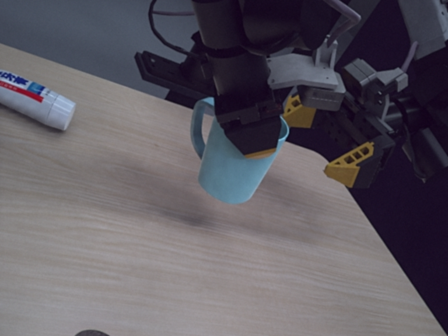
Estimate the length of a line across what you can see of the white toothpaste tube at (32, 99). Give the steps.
Physical span ≈ 4.1 cm
Edges: (26, 114), (40, 84)
Span in the image = √((40 − 26)² + (114 − 84)²) = 33 px
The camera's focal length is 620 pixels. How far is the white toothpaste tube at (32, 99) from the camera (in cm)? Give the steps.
Distance = focal length × physical span ÷ span in the image = 620 × 4.1 ÷ 33 = 77.0 cm
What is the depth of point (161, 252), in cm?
68.8
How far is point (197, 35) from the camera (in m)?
1.060
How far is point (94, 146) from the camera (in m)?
0.790
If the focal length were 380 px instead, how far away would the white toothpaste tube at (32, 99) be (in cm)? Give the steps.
Distance = focal length × physical span ÷ span in the image = 380 × 4.1 ÷ 33 = 47.2 cm
